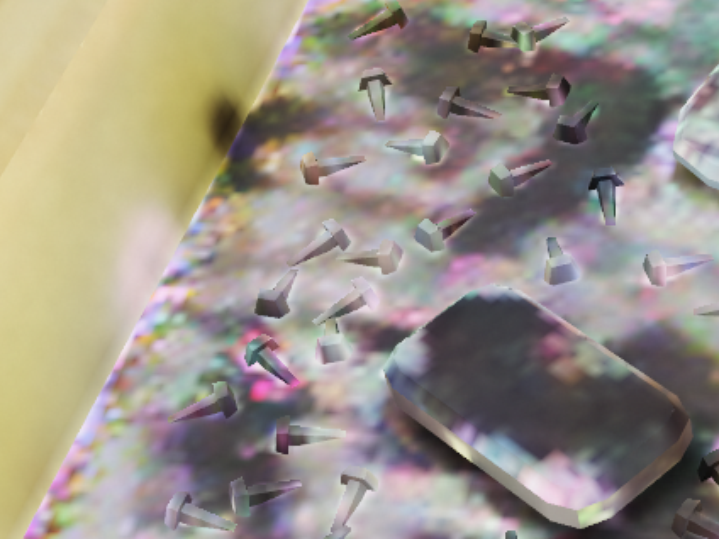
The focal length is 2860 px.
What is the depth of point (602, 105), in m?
0.24
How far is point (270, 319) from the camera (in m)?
0.22
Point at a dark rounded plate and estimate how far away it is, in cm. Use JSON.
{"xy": [548, 417], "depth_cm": 20.4}
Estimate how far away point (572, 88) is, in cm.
23.9
